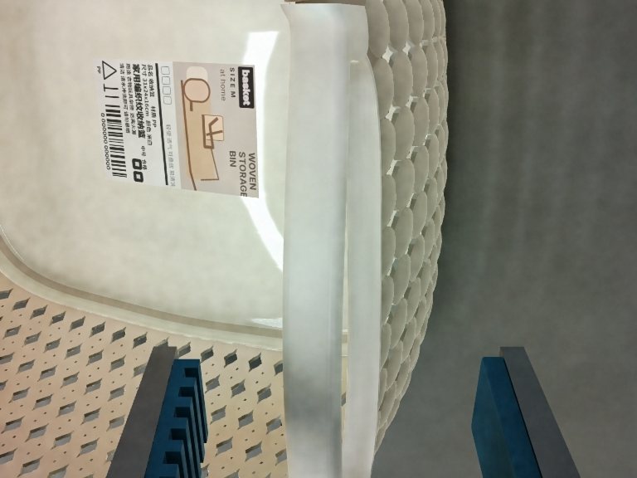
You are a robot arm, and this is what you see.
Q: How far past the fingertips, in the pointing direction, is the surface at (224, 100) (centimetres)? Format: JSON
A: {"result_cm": 18.7}
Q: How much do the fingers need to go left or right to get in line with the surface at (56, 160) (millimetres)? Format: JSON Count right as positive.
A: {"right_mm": -124}
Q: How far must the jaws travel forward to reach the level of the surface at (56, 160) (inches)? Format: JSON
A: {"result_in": 8.6}
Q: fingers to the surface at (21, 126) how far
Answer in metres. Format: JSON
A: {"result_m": 0.277}
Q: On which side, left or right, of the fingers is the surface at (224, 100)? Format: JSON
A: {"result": "left"}
